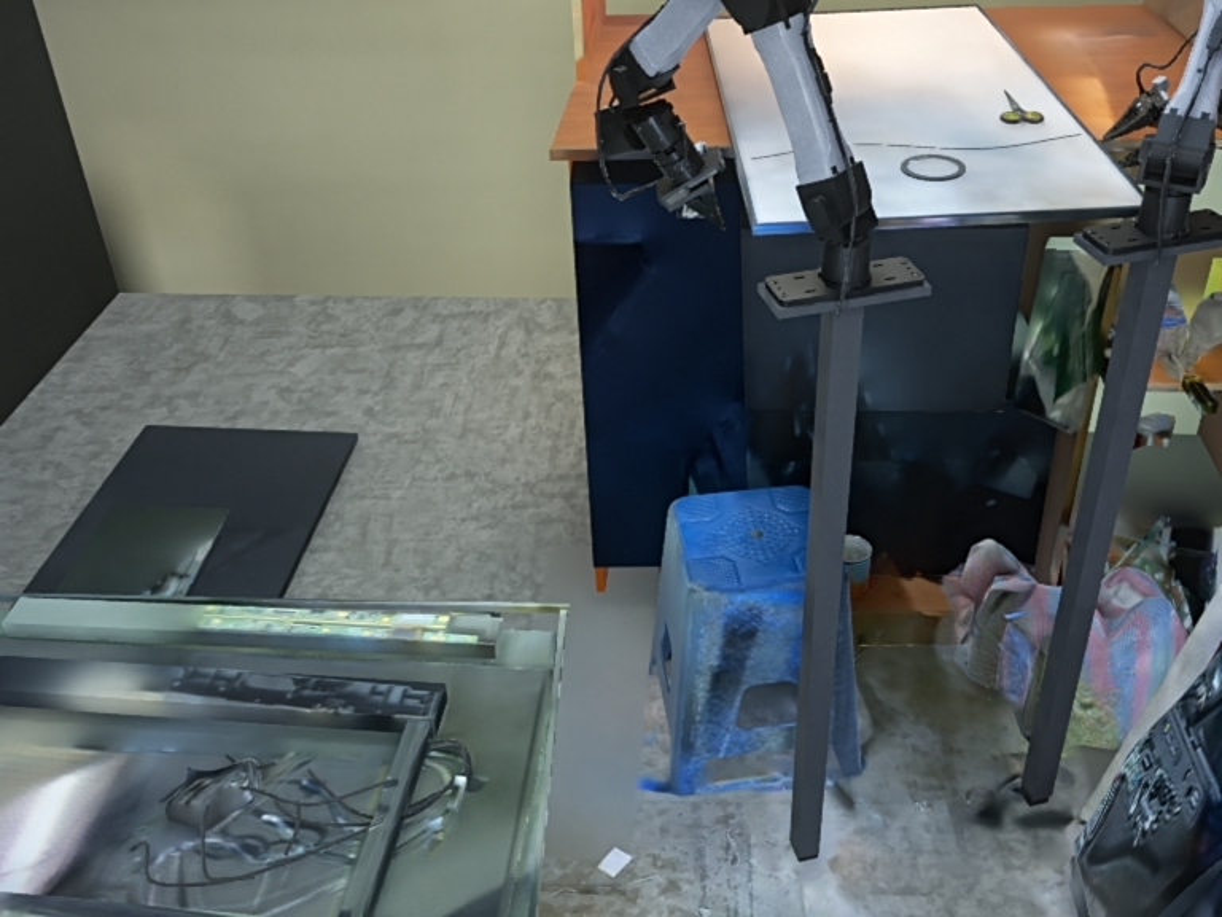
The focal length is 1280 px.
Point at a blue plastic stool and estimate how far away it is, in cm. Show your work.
Position in the image: (737, 578)
Endpoints: (719, 756), (735, 492)
Size in the image = sqrt((735 - 719)**2 + (756 - 492)**2) = 264 px
Physical size ~ 49.8 cm
Distance = focal length * physical size / size in the image = 1280 * 49.8 / 264 = 241.5 cm
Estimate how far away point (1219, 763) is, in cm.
184.4
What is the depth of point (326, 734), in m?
1.477
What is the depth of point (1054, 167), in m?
1.929
